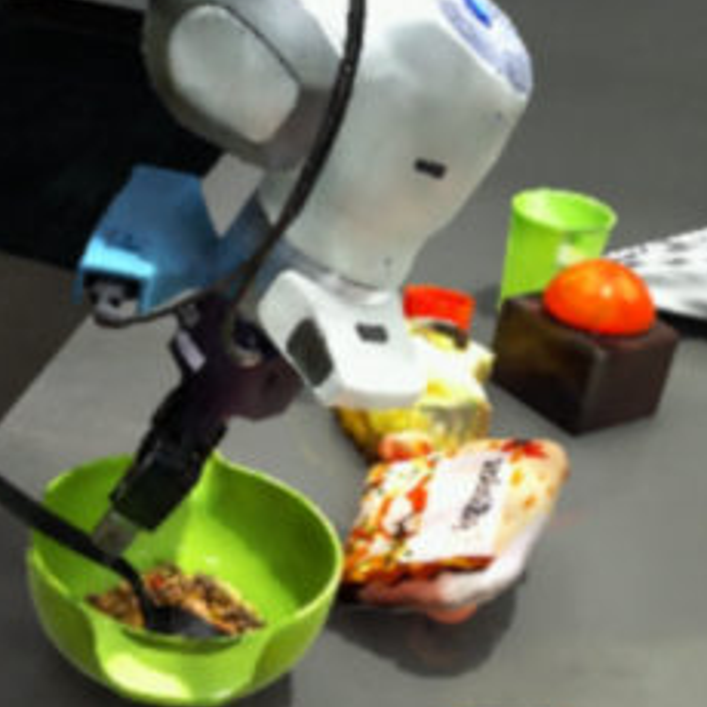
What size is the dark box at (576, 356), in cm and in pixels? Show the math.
Real size: about 13.3 cm
Edges: (504, 392), (655, 319)
Size in pixels = sqrt((655 - 504)^2 + (392 - 319)^2) = 168 px
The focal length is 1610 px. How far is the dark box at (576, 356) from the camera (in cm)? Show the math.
Distance = focal length * real size / size in pixels = 1610 * 13.3 / 168 = 127.5 cm
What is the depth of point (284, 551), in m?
1.017
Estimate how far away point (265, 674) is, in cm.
91.3
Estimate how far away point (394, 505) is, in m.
1.089
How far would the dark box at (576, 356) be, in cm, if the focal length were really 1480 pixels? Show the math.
Distance = focal length * real size / size in pixels = 1480 * 13.3 / 168 = 117.2 cm
